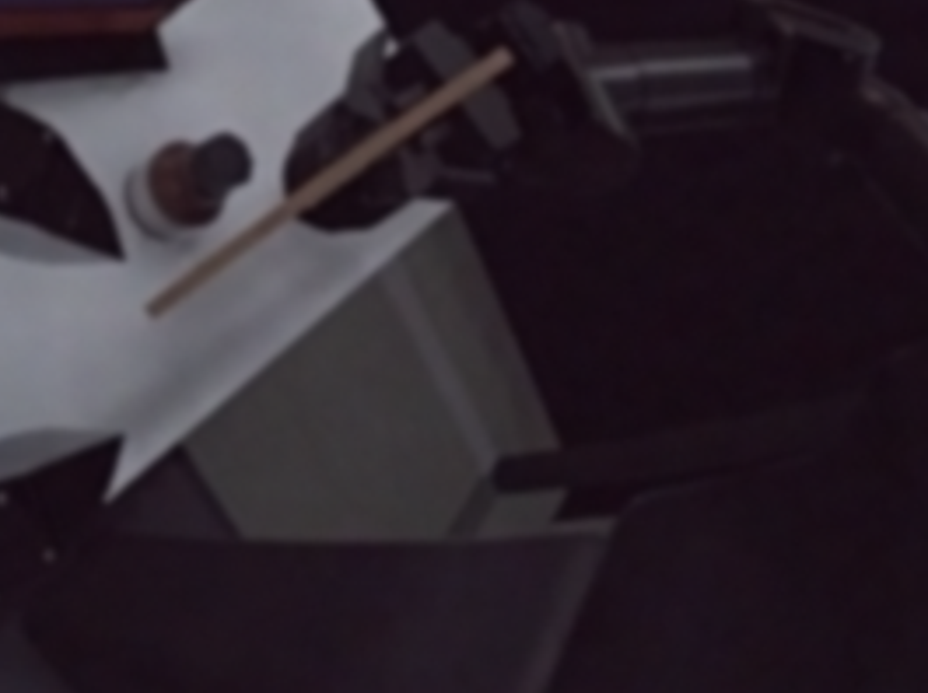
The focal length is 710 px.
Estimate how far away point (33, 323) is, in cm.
32.5
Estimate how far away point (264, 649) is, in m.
0.418
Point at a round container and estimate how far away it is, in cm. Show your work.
Position in the image: (166, 169)
Opposite edges: (144, 159), (201, 227)
Span in pixels = √((201 − 144)² + (227 − 159)²) = 89 px
True span ≈ 4.9 cm
Distance = focal length × true span / span in pixels = 710 × 4.9 / 89 = 39.1 cm
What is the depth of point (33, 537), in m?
0.126
